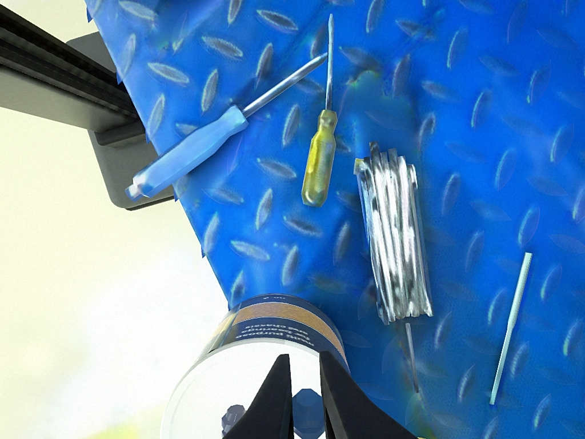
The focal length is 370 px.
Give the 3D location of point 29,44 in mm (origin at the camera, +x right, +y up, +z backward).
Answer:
(-384, 255, -536)

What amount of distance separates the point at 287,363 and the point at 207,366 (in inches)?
3.77

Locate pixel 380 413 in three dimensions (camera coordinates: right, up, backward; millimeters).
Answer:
(17, -36, -69)

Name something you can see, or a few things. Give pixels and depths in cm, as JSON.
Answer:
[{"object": "yellow screwdriver", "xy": [320, 166], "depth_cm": 24.5}, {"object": "thin metal rod", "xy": [526, 262], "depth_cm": 26.6}, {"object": "blue screwdriver", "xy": [203, 142], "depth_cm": 24.5}]

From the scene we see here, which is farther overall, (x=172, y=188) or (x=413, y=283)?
(x=172, y=188)

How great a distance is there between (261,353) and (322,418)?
0.080 m

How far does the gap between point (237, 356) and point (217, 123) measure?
149 mm

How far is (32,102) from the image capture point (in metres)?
0.616

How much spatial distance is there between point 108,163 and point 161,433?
3.150 ft

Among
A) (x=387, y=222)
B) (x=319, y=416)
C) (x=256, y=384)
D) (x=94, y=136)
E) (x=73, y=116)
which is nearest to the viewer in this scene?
(x=319, y=416)

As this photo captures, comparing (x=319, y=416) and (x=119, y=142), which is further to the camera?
(x=119, y=142)

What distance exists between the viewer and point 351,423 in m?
0.067

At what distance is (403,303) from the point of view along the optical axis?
249 millimetres

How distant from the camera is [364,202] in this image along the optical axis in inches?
9.89

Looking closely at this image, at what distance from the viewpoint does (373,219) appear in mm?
249

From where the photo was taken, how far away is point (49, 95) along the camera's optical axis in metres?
0.606

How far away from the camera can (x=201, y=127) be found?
9.79 inches

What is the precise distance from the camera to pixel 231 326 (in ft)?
0.708
